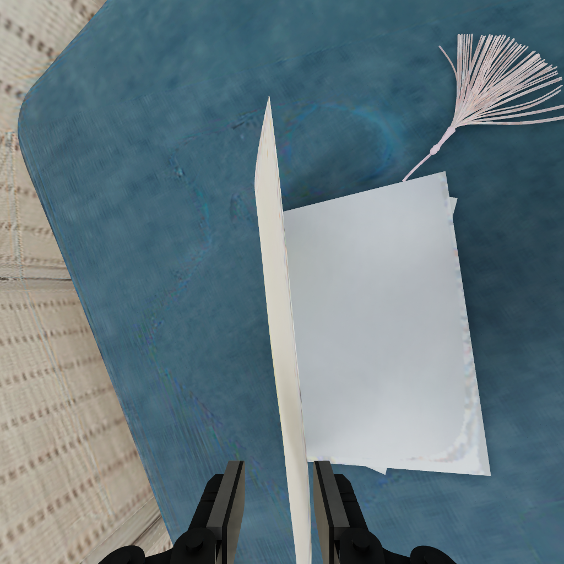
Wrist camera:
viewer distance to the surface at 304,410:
233 mm
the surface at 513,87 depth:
192 mm
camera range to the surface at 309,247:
235 mm
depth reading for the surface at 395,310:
212 mm
